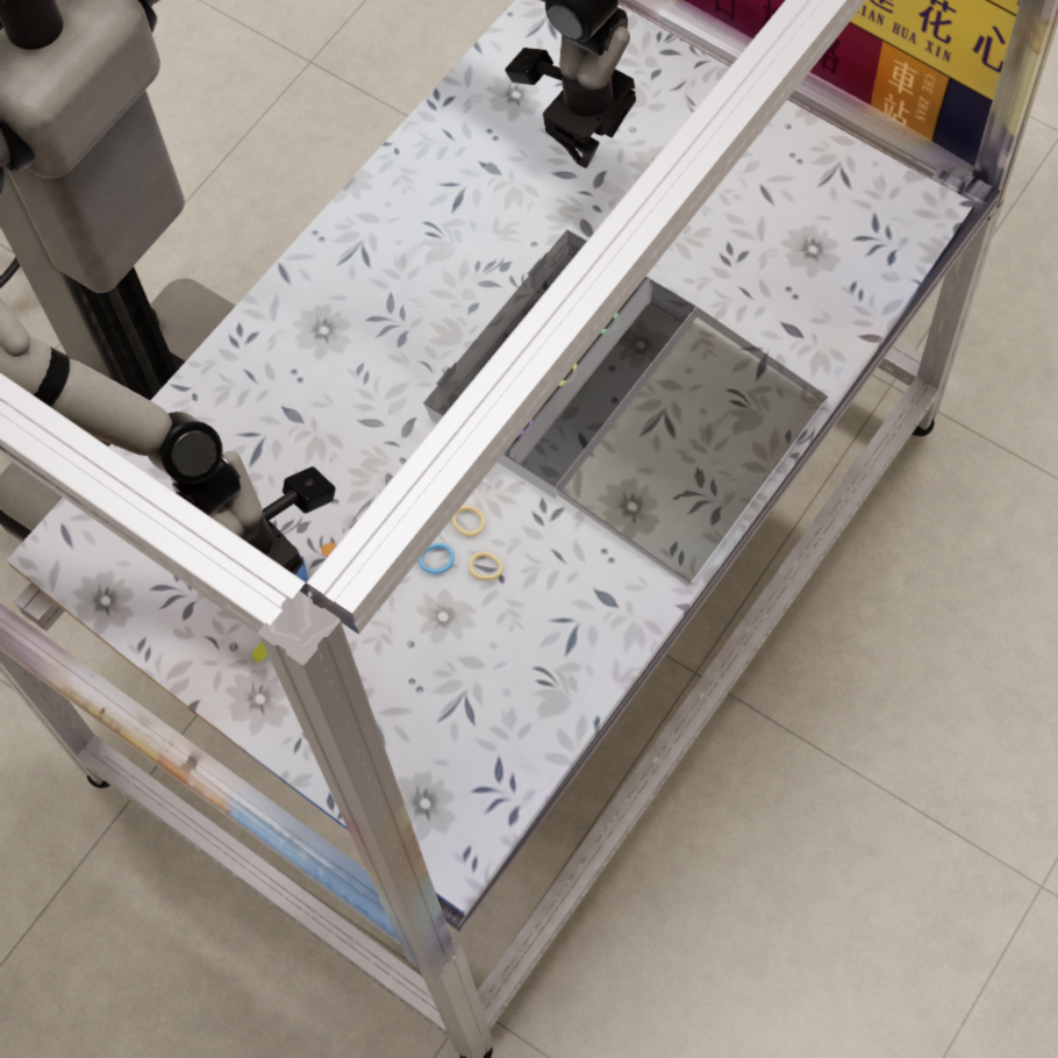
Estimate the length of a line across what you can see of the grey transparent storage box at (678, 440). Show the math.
Physical span ≈ 25.5 cm
Edges: (590, 376), (755, 497)
Apparent span = √((755 − 590)² + (497 − 376)²) = 205 px
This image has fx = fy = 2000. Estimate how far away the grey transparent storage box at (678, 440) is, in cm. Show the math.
Distance = focal length × physical span ÷ apparent span = 2000 × 25.5 ÷ 205 = 248.8 cm
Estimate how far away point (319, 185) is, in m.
3.476
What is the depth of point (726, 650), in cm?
291.2
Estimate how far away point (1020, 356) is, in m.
3.312
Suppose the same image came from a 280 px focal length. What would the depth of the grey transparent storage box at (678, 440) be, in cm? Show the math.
Distance = focal length × physical span ÷ apparent span = 280 × 25.5 ÷ 205 = 34.8 cm
